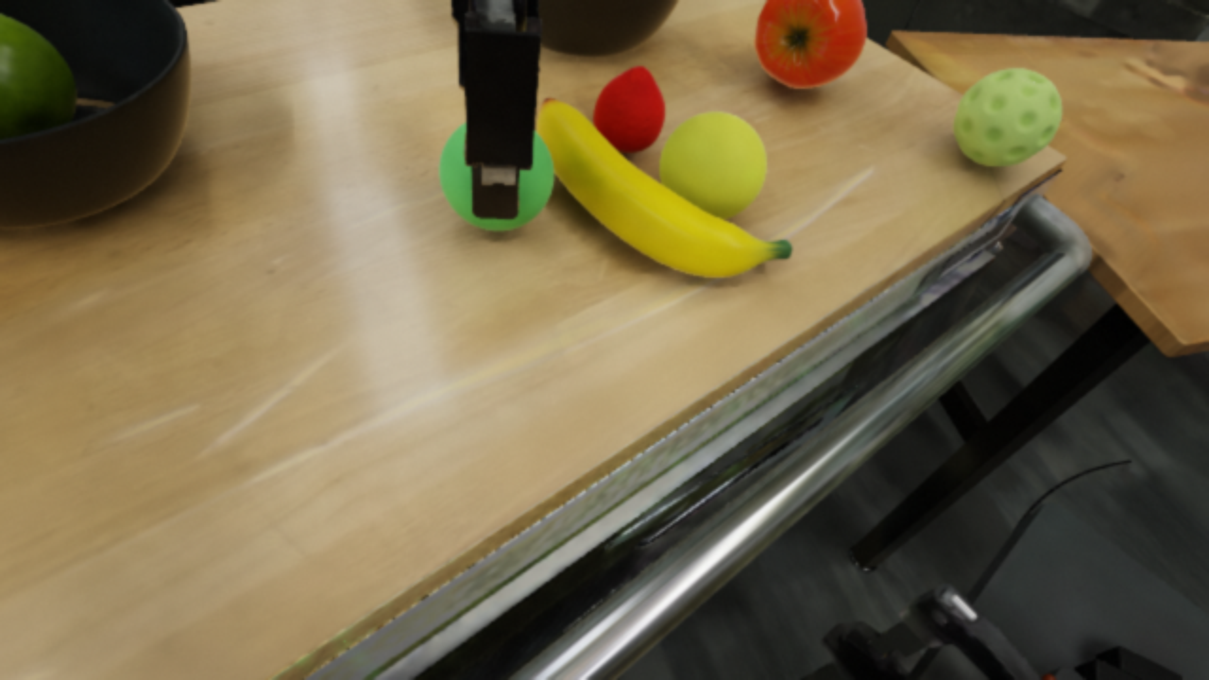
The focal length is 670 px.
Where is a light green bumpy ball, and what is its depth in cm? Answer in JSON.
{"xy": [1015, 135], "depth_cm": 44.7}
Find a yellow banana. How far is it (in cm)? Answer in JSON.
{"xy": [577, 140], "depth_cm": 38.3}
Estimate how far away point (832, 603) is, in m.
1.176
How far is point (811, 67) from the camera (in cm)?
48.2
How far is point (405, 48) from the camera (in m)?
0.481
